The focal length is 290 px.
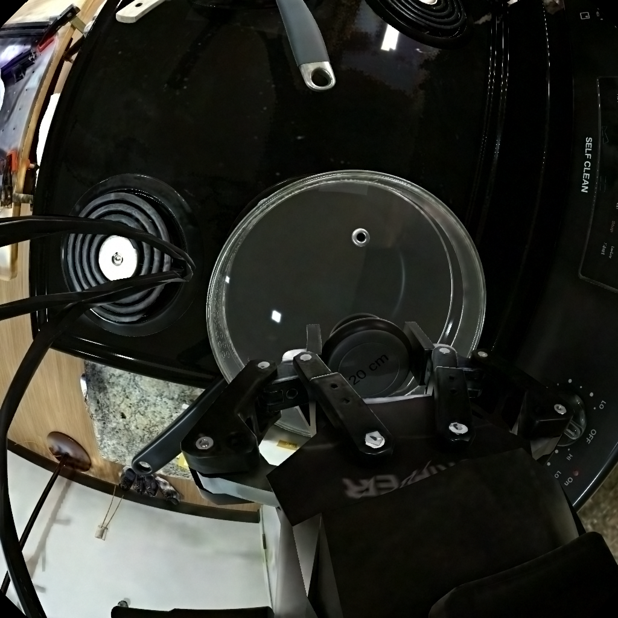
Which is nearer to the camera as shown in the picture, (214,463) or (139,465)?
(214,463)

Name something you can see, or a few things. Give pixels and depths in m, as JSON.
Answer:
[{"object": "stove burner coil", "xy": [431, 6], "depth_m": 0.210}, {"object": "grey pan", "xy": [300, 44], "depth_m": 0.167}]

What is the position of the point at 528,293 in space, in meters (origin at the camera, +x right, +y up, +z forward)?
(0.260, 0.018, 0.271)

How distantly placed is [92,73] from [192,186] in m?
0.222

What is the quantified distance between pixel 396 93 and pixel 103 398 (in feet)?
2.038

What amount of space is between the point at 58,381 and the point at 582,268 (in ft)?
6.664

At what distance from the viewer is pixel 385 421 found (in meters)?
0.087

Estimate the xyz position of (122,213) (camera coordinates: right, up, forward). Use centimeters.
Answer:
(-22.9, 11.7, 28.8)

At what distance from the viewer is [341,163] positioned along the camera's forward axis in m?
0.288

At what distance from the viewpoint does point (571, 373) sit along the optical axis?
17.2cm

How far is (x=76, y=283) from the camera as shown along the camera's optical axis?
0.263 m

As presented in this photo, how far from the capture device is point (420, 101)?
0.898 feet

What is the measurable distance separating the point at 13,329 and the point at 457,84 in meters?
2.109

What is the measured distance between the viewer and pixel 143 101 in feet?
0.735

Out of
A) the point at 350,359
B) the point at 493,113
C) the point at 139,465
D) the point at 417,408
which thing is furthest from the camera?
the point at 493,113

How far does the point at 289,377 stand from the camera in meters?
0.119

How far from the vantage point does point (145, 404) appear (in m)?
0.398

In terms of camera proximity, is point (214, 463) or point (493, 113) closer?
point (214, 463)
